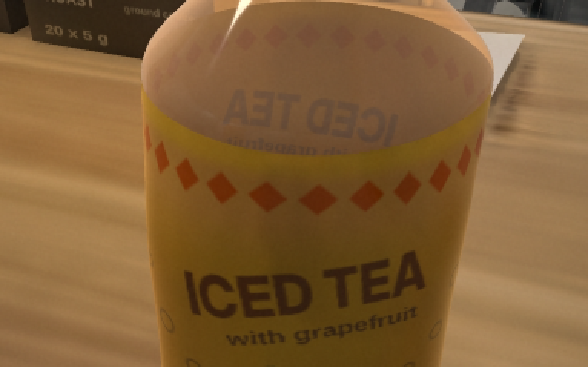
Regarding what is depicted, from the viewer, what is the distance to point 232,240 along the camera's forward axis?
111 millimetres

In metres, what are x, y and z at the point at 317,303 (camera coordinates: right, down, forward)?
(0.004, 0.022, 0.119)

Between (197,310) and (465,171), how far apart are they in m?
0.055

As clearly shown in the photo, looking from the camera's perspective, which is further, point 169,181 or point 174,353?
point 174,353

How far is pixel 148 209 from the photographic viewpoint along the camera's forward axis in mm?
124

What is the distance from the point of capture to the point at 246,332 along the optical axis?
12.3 cm

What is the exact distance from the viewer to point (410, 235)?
0.371ft

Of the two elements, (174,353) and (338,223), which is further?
(174,353)

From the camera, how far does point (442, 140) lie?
10.7 centimetres

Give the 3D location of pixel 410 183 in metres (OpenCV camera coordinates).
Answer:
(0.019, 0.000, 0.107)

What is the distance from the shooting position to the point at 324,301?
0.119m

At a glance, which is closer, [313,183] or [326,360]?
[313,183]

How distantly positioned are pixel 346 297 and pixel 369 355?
1.7 cm

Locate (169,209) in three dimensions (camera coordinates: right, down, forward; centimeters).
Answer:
(-2.2, 0.5, 11.5)

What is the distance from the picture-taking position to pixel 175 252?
0.118 metres

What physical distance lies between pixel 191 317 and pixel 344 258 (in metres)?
0.033

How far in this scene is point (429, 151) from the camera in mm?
106

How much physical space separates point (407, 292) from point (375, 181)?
27mm

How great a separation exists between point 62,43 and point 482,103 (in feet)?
1.370

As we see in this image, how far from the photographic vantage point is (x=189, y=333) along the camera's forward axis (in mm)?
127
